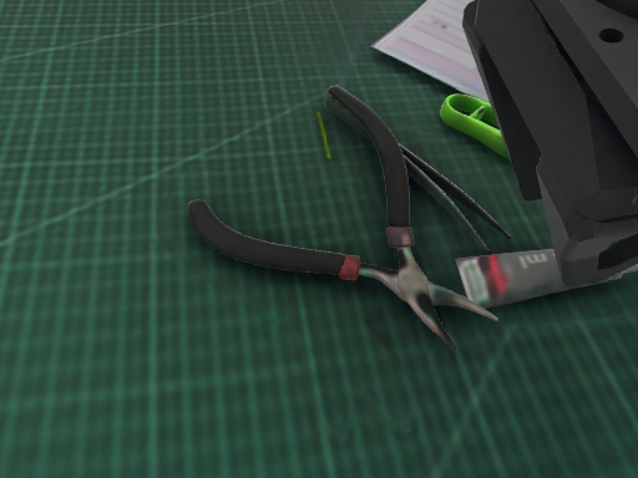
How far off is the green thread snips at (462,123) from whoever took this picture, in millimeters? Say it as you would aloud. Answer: two hundred thirty-two millimetres
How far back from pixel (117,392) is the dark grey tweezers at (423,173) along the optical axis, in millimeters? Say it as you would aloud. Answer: fifty-seven millimetres
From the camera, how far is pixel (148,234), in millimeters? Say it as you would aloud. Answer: one hundred eighty-nine millimetres
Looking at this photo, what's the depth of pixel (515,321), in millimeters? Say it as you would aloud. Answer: one hundred eighty millimetres
